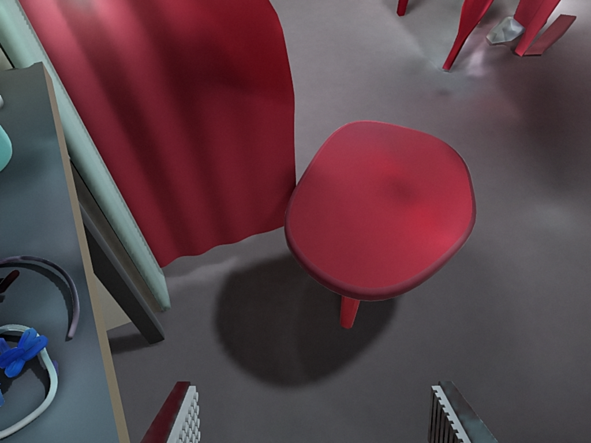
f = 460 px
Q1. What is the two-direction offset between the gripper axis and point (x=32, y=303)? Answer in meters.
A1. 0.235 metres left, 0.054 metres down.

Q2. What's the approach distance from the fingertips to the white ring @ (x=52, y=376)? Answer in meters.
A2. 0.161 metres.

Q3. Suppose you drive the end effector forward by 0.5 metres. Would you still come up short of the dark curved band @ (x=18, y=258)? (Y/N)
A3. N.

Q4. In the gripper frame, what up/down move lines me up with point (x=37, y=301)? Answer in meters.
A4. 0.052 metres down.

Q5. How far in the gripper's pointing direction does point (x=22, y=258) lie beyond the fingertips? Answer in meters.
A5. 0.239 metres.

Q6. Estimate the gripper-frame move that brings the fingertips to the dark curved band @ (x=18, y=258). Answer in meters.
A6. 0.256 metres left, 0.020 metres down, 0.240 metres forward.

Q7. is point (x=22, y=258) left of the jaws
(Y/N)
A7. Y.

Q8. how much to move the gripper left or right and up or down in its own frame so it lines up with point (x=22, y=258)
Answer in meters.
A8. 0.252 metres left, 0.020 metres down.

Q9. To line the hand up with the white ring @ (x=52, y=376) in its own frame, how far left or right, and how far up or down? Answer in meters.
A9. 0.193 metres left, 0.090 metres down.

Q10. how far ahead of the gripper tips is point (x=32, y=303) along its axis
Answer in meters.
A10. 0.216 metres.

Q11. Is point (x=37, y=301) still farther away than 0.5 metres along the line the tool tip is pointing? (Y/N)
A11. N.

